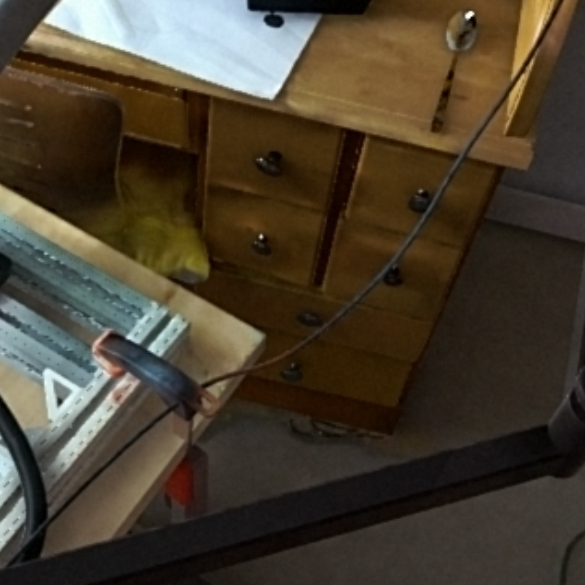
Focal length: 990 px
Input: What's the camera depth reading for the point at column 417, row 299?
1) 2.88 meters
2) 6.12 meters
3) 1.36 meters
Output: 3)
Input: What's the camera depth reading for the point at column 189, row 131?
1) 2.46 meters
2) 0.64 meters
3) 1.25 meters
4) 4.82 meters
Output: 3)
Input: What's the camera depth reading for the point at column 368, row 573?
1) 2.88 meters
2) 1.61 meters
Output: 2)
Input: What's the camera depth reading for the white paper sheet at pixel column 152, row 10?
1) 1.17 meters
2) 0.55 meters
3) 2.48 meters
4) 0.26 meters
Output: 1)
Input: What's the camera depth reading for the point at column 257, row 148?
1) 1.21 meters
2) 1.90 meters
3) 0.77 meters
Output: 1)
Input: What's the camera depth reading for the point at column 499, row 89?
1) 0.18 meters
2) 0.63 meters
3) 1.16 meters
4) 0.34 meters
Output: 3)
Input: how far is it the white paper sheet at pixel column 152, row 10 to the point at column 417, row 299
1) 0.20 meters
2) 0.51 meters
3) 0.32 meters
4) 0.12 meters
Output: 2)
